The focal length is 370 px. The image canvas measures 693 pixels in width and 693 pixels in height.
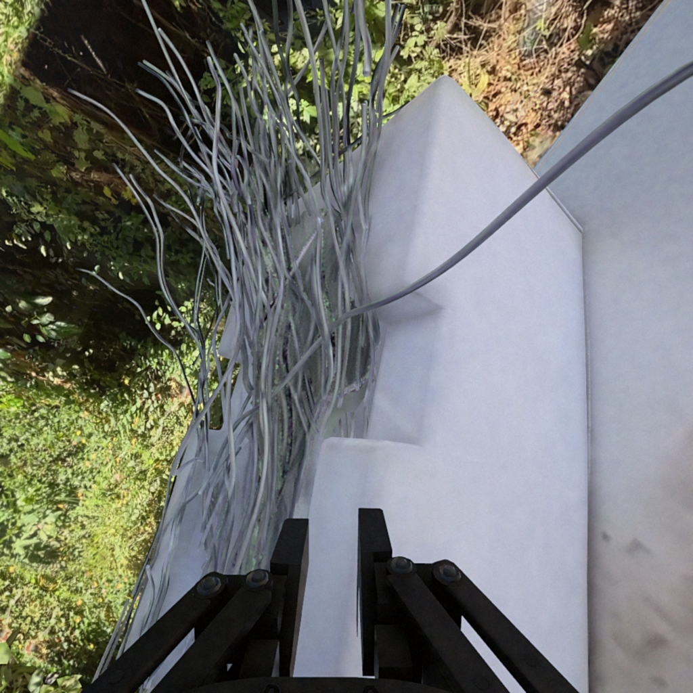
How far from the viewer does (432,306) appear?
0.202m

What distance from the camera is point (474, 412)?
0.660ft

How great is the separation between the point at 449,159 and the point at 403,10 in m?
0.080

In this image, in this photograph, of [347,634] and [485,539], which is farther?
[485,539]

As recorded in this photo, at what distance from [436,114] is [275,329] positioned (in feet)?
0.544

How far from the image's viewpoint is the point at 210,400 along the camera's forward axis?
179mm

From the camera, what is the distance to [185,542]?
1.060 feet

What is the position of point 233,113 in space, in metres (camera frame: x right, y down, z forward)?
(-0.082, -0.170, 0.268)

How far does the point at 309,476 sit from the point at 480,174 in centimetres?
22.6

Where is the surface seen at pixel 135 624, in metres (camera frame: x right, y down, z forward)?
(-0.183, 0.242, 0.320)

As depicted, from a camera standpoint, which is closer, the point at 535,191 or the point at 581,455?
the point at 535,191

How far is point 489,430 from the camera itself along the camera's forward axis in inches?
8.15

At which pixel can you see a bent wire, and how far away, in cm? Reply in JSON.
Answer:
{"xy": [230, 494], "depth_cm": 22.6}

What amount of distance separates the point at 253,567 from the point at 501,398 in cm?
19.7

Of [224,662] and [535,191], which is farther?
[535,191]

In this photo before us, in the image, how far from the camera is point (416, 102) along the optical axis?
24.8cm

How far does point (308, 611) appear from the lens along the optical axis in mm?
162

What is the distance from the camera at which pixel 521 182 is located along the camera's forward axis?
0.276 metres
